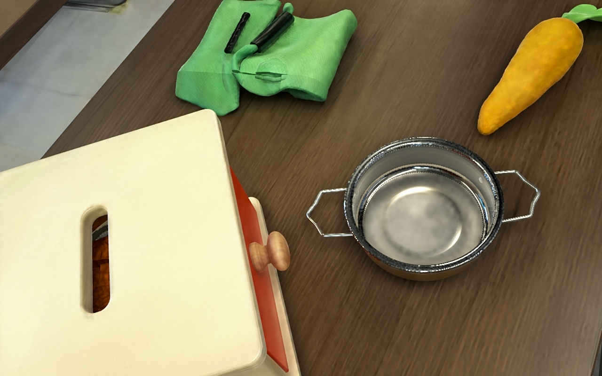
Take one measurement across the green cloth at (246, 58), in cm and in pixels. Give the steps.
Physical size ≈ 13.8 cm
Edge pixels: (189, 58), (341, 58)
Size in pixels = 341 - 189 = 152 px
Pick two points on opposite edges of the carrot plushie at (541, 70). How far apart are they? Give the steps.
Physical size ≈ 3.7 cm
Edge pixels: (516, 53), (557, 82)
Size in pixels = √((557 - 516)² + (82 - 53)²) = 50 px
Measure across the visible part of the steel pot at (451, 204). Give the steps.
Physical size ≈ 9.8 cm
Edge pixels: (388, 272), (457, 143)
Size in pixels = √((457 - 388)² + (272 - 143)²) = 146 px
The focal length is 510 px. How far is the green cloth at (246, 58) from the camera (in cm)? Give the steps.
Distance from the camera = focal length × physical size / size in pixels = 510 × 13.8 / 152 = 46.3 cm
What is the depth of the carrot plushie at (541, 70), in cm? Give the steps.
Distance from the camera = focal length × physical size / size in pixels = 510 × 3.7 / 50 = 37.7 cm
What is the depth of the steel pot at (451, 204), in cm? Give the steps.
Distance from the camera = focal length × physical size / size in pixels = 510 × 9.8 / 146 = 34.2 cm
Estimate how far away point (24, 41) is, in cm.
35.2
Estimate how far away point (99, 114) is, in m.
0.469
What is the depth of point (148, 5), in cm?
173.2
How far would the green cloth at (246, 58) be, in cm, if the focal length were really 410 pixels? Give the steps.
Distance from the camera = focal length × physical size / size in pixels = 410 × 13.8 / 152 = 37.2 cm
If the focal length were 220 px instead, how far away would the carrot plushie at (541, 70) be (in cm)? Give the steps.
Distance from the camera = focal length × physical size / size in pixels = 220 × 3.7 / 50 = 16.3 cm
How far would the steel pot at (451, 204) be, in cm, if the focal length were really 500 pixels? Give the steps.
Distance from the camera = focal length × physical size / size in pixels = 500 × 9.8 / 146 = 33.6 cm
